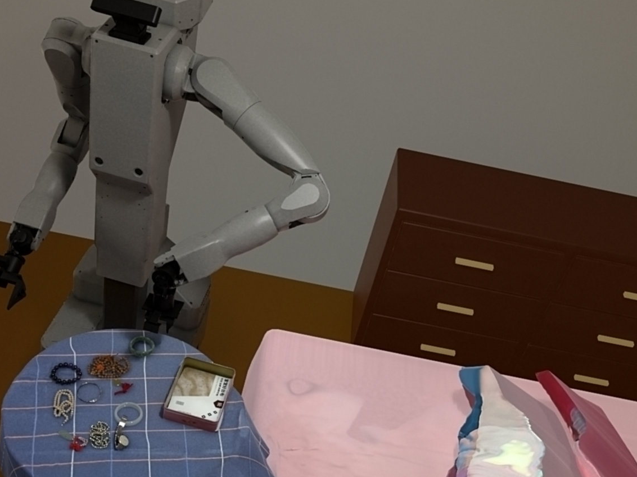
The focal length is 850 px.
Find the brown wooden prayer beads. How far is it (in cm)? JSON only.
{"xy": [108, 357], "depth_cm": 238.0}
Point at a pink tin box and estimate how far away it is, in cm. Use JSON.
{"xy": [230, 373], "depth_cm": 240.9}
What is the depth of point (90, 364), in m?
2.365
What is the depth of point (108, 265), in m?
2.786
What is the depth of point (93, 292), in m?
3.121
